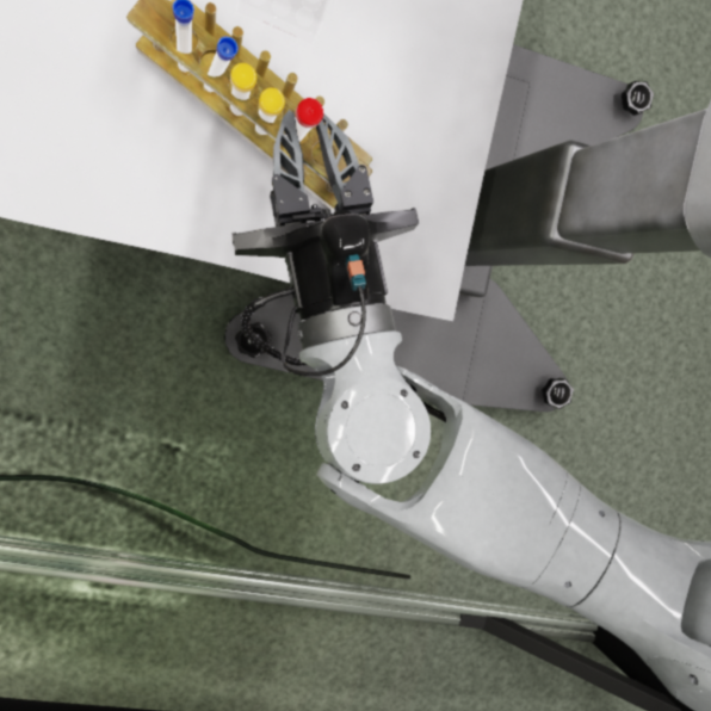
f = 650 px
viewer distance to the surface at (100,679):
1.30 m
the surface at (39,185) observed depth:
0.62 m
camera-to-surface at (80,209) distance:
0.63 m
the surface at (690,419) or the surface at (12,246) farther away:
the surface at (690,419)
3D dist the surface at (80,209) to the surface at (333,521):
0.91 m
